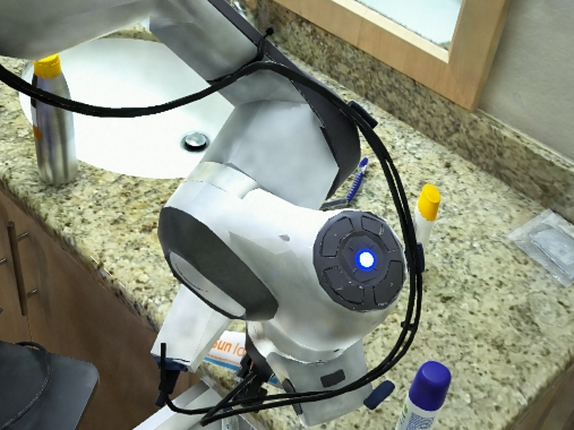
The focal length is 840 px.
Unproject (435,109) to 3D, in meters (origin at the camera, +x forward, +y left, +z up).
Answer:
(1.272, -0.224, 0.160)

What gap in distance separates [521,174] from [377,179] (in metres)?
0.206

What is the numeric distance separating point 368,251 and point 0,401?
65.0 cm

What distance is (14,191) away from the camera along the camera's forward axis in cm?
113.2

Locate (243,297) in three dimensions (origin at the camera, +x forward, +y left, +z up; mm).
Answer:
(578, 30, -57)

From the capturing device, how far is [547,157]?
1170mm

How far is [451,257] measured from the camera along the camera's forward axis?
1117 mm

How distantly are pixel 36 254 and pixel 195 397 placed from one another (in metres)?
0.409

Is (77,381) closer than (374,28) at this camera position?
Yes

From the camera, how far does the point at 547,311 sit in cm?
106.4

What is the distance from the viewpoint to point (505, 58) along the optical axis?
1171 millimetres

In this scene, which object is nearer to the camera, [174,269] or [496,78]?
[174,269]

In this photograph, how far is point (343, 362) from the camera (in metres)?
0.673

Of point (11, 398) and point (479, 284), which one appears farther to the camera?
point (479, 284)

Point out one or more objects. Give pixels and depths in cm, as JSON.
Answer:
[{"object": "white container", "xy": [416, 429], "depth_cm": 85.9}, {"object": "spray bottle", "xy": [61, 130], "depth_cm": 108.2}, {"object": "flat packet", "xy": [543, 239], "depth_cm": 114.9}]

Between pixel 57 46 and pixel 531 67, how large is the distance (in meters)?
0.793

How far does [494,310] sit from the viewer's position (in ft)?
3.463

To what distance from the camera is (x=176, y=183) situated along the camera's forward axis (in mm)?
1168
